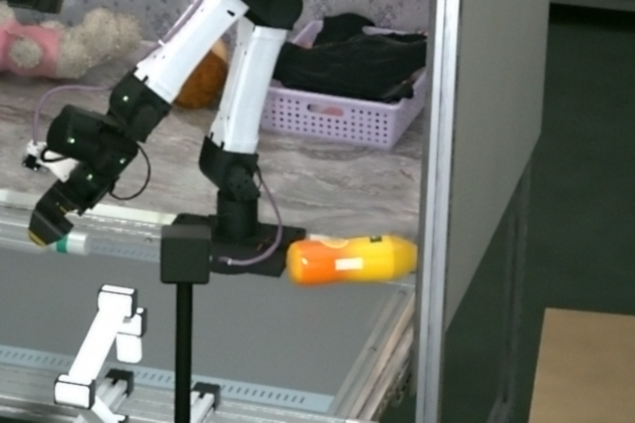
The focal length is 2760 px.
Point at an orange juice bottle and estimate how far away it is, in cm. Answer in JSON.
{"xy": [391, 251], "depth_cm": 398.7}
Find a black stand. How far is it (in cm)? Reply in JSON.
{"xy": [182, 249], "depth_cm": 285.4}
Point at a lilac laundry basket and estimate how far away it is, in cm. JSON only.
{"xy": [360, 136], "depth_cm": 448.8}
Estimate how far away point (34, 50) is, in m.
4.63
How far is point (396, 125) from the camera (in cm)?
447.1
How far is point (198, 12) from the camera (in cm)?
395.4
